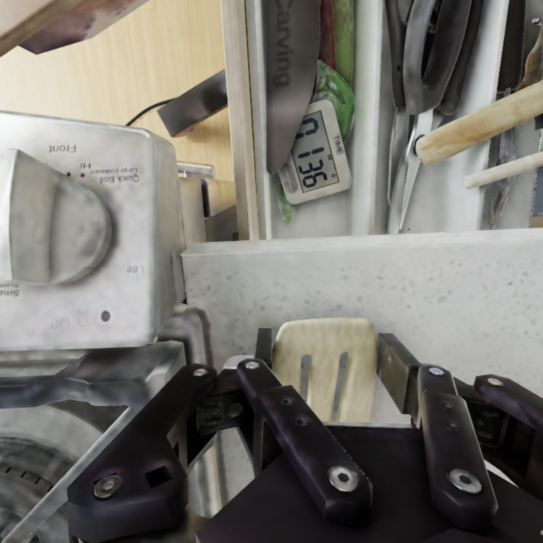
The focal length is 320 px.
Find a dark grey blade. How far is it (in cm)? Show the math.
Pixel: (295, 82)
Edge pixels: (266, 87), (313, 87)
Size in the image = 313 - 266 = 47 px
Actual size ≈ 4.0 cm
Depth = focal length × actual size / size in the image = 320 × 4.0 / 47 = 27.2 cm
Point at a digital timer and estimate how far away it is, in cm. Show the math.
Pixel: (314, 150)
Edge pixels: (301, 121), (320, 197)
Size in the image = √((320 - 301)² + (197 - 121)²) = 78 px
Actual size ≈ 6.7 cm
Depth = focal length × actual size / size in the image = 320 × 6.7 / 78 = 27.5 cm
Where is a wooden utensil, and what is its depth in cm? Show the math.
Pixel: (436, 148)
Edge pixels: (476, 110), (489, 138)
Size in the image = √((489 - 476)² + (138 - 110)²) = 31 px
Actual size ≈ 2.4 cm
Depth = focal length × actual size / size in the image = 320 × 2.4 / 31 = 24.8 cm
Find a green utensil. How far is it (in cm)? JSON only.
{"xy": [340, 25], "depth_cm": 27.3}
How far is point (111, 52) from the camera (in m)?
0.94
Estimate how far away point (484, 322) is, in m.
0.18
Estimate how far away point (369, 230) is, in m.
0.28
